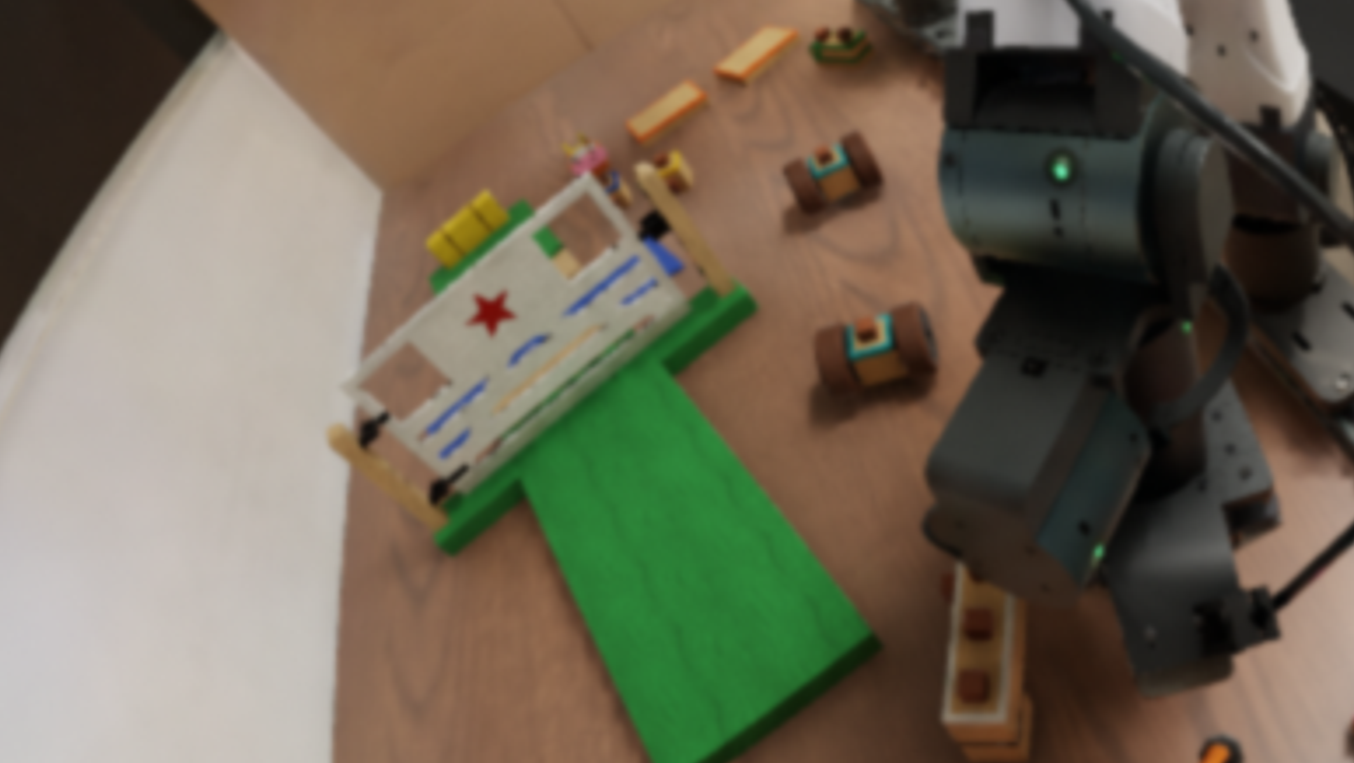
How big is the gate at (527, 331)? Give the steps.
Physical size ~ 25.2 cm
Opposite edges: (398, 437), (646, 234)
Size in pixels = sqrt((646 - 398)**2 + (437 - 234)**2) = 320 px
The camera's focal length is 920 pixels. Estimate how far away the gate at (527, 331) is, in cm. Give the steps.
Distance from the camera = focal length * physical size / size in pixels = 920 * 25.2 / 320 = 72.5 cm
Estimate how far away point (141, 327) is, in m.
0.763
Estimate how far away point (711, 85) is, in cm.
102.8
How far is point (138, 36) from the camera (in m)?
1.027
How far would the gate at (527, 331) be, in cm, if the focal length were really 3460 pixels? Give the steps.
Distance from the camera = focal length * physical size / size in pixels = 3460 * 25.2 / 320 = 272.5 cm
